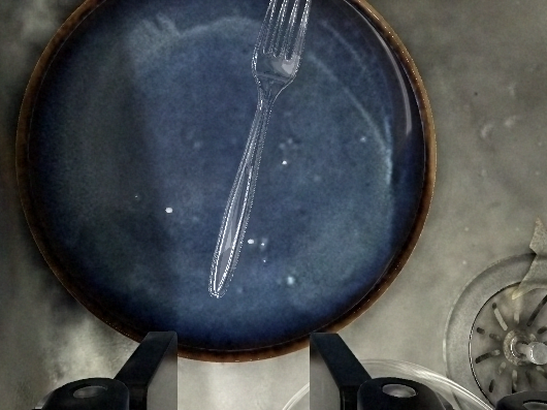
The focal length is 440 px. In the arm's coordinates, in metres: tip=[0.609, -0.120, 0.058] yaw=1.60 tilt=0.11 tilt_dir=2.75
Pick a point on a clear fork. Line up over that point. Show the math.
Clear fork: at (235, 221)
Where the gripper would land: (232, 313)
Error right in the image ≈ 0.001 m
Error up in the image ≈ 0.048 m
Image right, in the arm's axes = (cos(yaw), sin(yaw)) = (cos(1.60), sin(1.60)) = (-0.029, 1.000)
Image up, in the arm's axes = (-sin(yaw), cos(yaw)) = (-1.000, -0.029)
Move = error right · image right + error up · image up = 0.001 · (-0.029, 1.000) + 0.048 · (-1.000, -0.029) = (-0.048, 0.000) m
Target = tip + move = (0.609, -0.120) + (-0.048, 0.000) = (0.561, -0.120) m
Length of the move = √((-0.048)² + 0.000²) = 0.048 m
Already lined up (within 0.02 m)? 0.048 ≥ 0.02, so no
